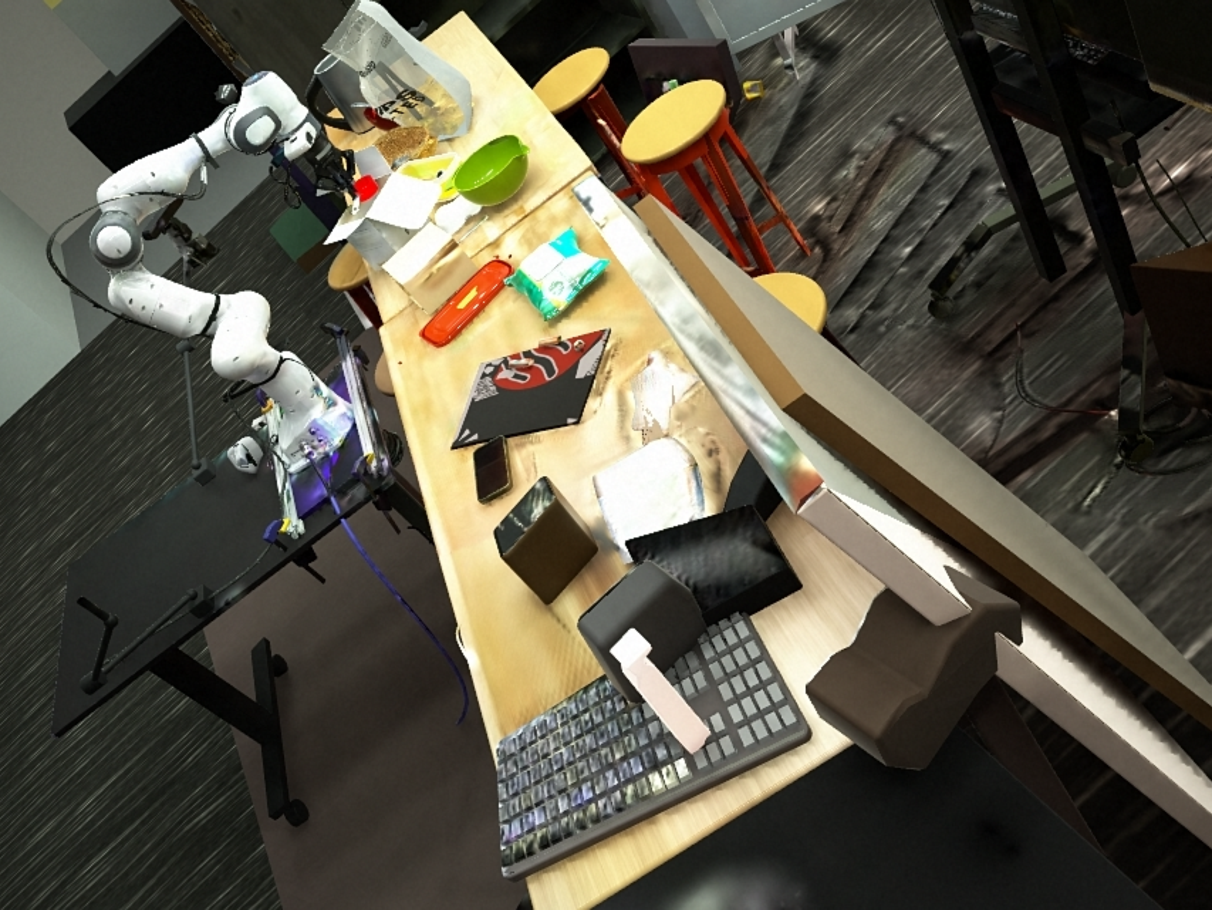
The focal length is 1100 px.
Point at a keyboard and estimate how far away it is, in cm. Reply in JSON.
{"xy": [567, 805], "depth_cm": 135.6}
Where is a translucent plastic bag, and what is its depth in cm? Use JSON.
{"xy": [429, 104], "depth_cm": 293.3}
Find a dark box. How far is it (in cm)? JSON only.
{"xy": [529, 531], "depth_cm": 155.3}
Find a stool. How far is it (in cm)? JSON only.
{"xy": [678, 138], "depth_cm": 289.9}
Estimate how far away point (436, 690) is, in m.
3.10
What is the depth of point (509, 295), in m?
2.27
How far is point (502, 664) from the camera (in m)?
1.61
